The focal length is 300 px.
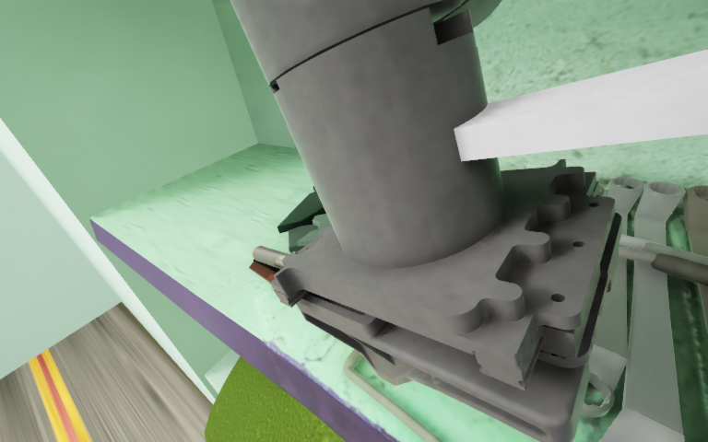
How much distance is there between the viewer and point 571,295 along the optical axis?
0.061 metres

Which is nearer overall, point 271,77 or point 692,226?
point 271,77

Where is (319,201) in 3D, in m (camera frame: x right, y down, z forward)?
(-0.048, -0.028, 0.412)

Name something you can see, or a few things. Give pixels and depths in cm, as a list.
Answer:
- bent rod (366, 386): 20.6 cm
- long extension bar (626, 240): 26.1 cm
- ring spanner (657, 413): 15.2 cm

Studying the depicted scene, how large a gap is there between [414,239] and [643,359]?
20.3 cm

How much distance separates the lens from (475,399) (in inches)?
3.11

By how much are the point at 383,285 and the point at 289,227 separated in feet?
1.004

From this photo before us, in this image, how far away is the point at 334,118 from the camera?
6.7 cm

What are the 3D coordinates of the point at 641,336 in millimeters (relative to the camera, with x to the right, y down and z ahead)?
(185, 75, 191)

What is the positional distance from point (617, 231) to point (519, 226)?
3.5cm

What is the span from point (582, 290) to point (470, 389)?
0.111 ft

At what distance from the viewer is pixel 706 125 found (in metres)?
0.043

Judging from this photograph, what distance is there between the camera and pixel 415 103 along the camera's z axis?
0.064 metres

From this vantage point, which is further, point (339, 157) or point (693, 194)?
point (693, 194)

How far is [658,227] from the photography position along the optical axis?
0.292m

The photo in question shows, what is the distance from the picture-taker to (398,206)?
7.3cm

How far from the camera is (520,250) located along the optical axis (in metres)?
0.073

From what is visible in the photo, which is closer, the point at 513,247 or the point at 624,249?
the point at 513,247
